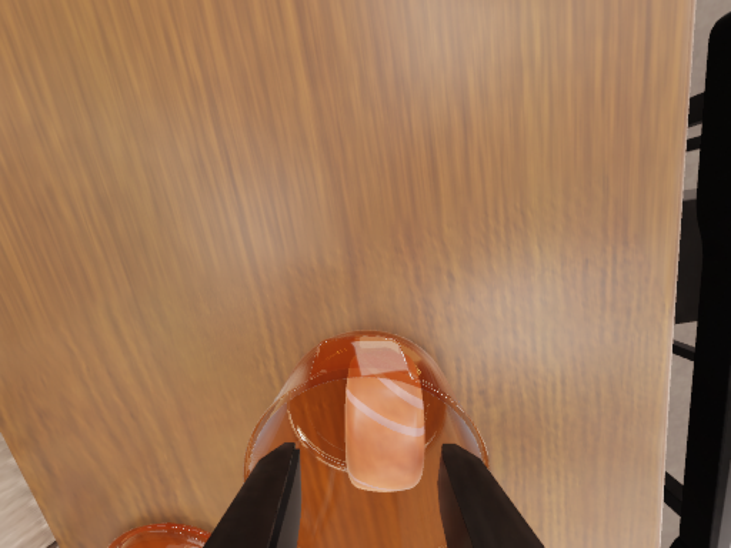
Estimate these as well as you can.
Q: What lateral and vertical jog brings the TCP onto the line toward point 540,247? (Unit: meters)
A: You'd go 0.075 m to the right and 0.074 m up.
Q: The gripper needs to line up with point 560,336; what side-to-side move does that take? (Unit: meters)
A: Something like 0.090 m to the right.
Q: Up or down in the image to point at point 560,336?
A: Needs to go up.
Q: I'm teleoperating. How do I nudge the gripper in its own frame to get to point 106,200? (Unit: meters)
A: The fingertips need to go 0.114 m to the left, 0.094 m up and 0.041 m forward.
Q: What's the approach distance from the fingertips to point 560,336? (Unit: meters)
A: Approx. 0.038 m.
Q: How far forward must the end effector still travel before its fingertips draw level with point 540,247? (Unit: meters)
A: 0.038 m.
